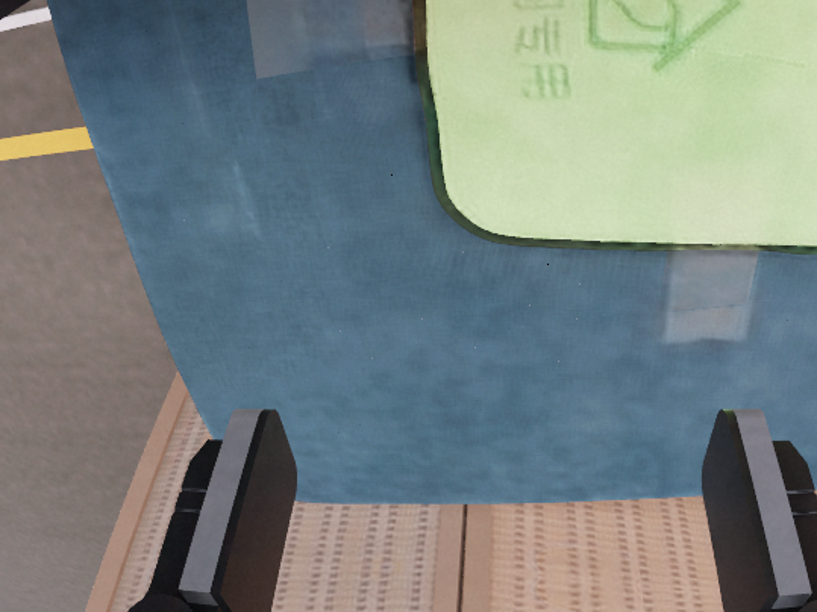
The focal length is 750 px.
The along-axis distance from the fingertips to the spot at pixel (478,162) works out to 0.257 metres.
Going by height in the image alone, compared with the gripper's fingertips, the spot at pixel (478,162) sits higher.
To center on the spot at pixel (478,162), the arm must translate left.
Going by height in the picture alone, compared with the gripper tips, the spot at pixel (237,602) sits lower.
